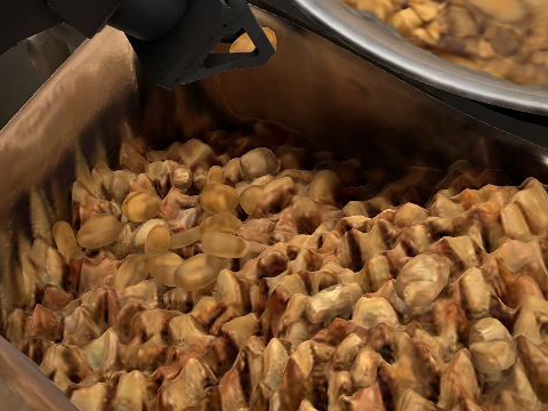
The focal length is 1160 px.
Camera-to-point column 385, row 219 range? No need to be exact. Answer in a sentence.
In this image, the depth of point column 385, row 219 is roughly 75 cm.
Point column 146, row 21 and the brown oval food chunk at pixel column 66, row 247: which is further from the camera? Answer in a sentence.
Seen from the camera, of point column 146, row 21 and the brown oval food chunk at pixel column 66, row 247 the further one is the brown oval food chunk at pixel column 66, row 247.
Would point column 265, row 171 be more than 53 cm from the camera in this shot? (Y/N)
Y
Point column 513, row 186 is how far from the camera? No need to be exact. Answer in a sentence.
Point column 513, row 186 sits 76 cm from the camera.
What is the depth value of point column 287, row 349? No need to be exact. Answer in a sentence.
The camera sees point column 287, row 349 at a depth of 72 cm.
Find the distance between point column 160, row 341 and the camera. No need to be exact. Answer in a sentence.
The range from the camera to point column 160, row 341 is 80 cm.
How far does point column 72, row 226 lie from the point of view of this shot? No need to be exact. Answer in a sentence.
From the viewpoint of this photo, point column 72, row 226 is 92 cm away.
